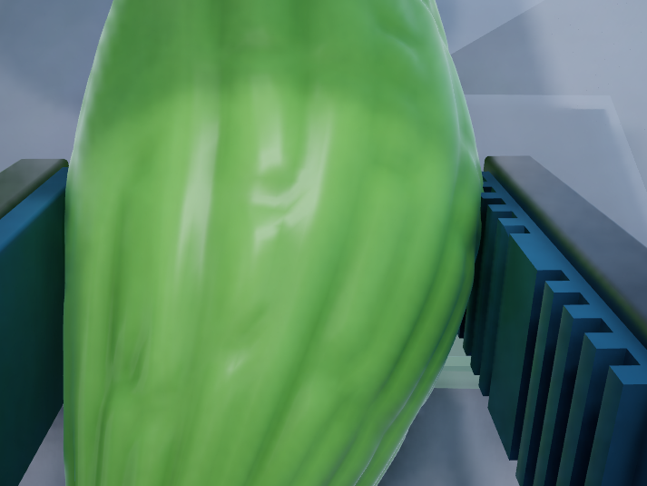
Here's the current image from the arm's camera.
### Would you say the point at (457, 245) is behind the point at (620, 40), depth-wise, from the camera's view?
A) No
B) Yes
A

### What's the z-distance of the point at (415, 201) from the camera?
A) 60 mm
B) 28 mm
A

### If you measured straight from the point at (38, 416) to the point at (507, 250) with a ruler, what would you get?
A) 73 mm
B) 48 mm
B

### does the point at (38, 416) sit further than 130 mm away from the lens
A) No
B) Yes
A

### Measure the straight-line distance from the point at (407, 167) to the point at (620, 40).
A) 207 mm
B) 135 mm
B

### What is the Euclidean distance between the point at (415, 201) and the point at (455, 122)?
13 mm

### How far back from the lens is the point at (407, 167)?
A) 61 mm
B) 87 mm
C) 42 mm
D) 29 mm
A

